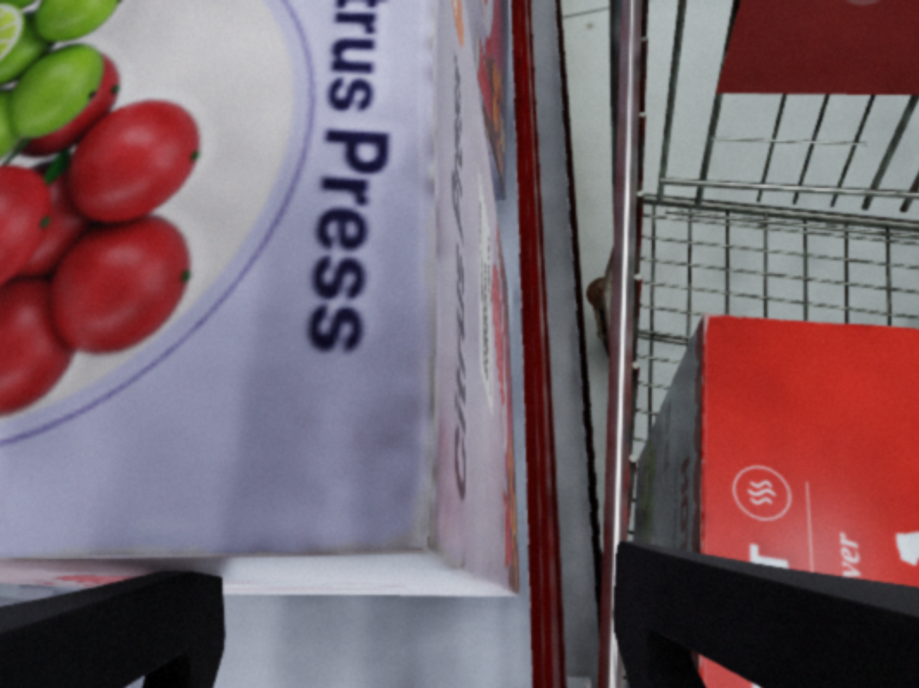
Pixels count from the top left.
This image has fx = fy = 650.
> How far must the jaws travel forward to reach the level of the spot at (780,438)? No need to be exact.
around 16 centimetres
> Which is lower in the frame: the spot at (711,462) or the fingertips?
the fingertips
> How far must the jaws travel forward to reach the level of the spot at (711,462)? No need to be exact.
around 16 centimetres
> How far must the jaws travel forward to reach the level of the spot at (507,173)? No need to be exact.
around 20 centimetres
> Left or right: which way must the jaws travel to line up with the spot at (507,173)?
right
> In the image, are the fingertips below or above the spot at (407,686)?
above
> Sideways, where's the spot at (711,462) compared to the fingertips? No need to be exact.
right 12 centimetres
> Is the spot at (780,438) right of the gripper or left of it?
right
